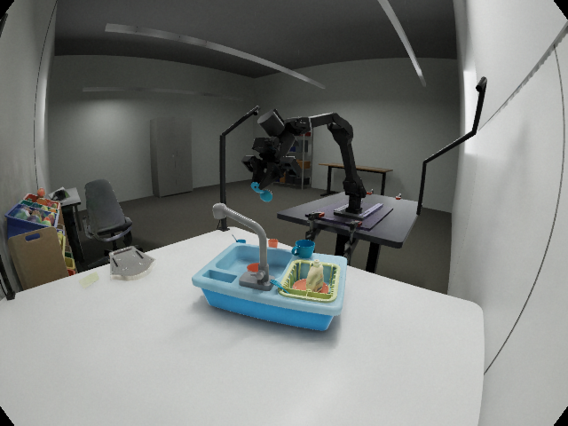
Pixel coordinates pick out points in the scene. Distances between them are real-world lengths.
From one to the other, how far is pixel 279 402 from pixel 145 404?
25.3cm

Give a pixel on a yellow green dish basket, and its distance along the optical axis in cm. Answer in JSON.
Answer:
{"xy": [285, 286], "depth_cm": 55.1}

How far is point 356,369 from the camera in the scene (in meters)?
0.406

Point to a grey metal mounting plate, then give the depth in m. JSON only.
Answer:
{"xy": [126, 260], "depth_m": 0.769}

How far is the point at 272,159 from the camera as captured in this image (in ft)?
2.180

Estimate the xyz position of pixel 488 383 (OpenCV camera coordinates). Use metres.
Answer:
(0.423, 0.353, 0.263)

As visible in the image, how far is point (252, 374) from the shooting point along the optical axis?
0.399m

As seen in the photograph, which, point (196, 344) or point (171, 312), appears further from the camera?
point (171, 312)

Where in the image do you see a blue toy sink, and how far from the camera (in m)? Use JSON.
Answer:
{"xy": [225, 278], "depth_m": 0.610}

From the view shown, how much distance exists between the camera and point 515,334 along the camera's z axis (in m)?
0.253

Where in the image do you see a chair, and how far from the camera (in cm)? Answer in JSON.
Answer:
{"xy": [97, 201], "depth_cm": 157.1}

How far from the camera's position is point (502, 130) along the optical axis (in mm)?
590

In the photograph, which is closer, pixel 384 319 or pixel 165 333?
pixel 165 333

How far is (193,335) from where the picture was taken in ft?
1.605

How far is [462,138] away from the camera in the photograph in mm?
755

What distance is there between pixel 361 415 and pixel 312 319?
256mm

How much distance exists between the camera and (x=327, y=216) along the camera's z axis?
1.037 m

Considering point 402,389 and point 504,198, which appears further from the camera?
point 504,198

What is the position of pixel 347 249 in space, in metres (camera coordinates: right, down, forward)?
(0.244, 0.142, 0.881)

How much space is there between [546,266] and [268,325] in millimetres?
621

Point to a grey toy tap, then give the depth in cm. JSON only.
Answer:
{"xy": [221, 209], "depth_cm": 52.2}

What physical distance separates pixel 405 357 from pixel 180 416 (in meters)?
0.479
